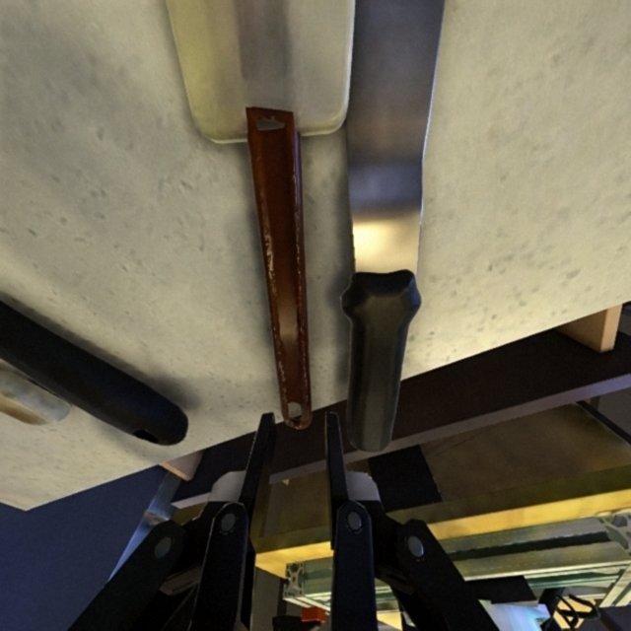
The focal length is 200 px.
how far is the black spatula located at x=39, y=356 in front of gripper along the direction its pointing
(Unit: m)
0.007 m
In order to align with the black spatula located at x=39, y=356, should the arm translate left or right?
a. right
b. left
b
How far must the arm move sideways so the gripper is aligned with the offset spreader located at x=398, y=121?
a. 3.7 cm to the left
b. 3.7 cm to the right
b
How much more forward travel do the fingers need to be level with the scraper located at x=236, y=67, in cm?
1.2 cm
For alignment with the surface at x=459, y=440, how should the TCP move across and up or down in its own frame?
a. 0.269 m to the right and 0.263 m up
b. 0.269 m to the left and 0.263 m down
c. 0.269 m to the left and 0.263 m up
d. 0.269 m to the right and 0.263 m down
d
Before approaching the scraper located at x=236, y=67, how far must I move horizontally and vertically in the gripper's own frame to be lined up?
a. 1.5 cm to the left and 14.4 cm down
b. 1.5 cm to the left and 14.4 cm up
b
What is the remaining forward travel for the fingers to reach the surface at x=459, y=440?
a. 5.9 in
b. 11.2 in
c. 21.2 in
a
